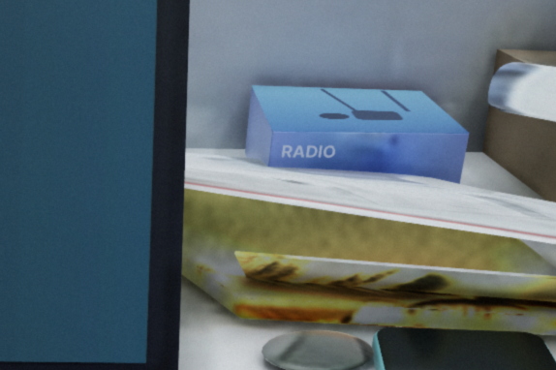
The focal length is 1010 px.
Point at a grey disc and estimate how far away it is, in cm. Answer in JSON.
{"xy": [301, 353], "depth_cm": 42.3}
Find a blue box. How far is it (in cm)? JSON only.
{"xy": [385, 123], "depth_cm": 64.6}
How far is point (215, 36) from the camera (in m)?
0.715
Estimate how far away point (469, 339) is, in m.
0.447
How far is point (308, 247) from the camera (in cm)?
53.0
